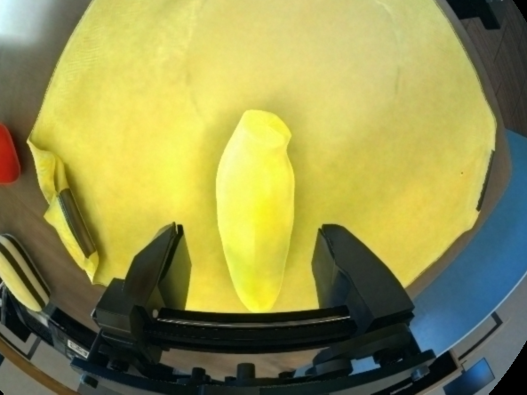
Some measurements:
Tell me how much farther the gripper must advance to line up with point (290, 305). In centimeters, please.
2.4

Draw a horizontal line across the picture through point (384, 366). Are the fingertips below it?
No.

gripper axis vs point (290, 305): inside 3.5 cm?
No.

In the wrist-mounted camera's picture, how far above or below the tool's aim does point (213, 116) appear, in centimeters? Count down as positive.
-5.0

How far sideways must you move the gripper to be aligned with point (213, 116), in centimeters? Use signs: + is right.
-1.7

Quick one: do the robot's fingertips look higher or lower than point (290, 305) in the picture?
Higher.

